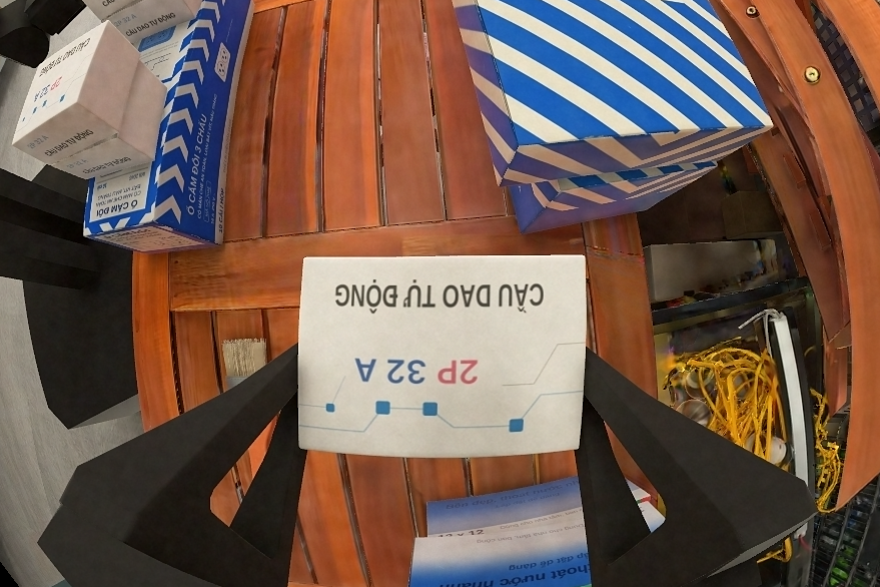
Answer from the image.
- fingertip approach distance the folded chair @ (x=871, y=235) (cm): 3.8
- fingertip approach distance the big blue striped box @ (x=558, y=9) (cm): 8.0
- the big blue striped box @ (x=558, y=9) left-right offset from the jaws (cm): right 4.5
